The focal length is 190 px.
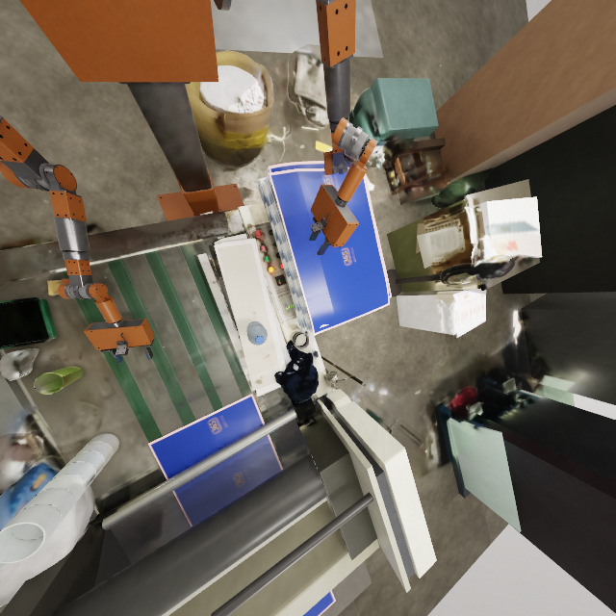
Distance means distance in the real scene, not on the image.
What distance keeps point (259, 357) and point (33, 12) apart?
99.8 cm

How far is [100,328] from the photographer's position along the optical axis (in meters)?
0.636

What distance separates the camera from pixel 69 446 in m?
0.785

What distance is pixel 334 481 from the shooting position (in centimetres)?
75.6

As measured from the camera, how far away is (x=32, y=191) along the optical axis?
1336 mm

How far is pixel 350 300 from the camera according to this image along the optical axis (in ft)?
3.051

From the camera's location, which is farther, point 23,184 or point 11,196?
point 11,196

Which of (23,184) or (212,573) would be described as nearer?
(23,184)

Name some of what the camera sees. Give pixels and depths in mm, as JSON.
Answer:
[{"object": "blue rectangular sheet", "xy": [218, 426], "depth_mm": 963}, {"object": "green plastic cup", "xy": [43, 384], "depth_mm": 687}, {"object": "white plastic board", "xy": [232, 259], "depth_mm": 922}, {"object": "segmented white cylinder", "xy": [45, 498], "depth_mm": 566}]

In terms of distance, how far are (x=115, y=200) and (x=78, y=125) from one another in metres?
0.536

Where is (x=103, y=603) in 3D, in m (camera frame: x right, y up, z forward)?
(-0.621, -0.898, 0.585)

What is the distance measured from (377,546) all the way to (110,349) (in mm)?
1369

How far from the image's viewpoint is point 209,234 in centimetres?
91.1

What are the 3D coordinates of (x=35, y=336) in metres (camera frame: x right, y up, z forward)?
(-1.006, -0.105, 0.711)

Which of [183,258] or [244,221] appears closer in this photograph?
[183,258]

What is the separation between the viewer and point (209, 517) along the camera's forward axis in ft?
2.401

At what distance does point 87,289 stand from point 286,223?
677 mm

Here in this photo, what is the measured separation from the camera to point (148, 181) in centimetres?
154.5
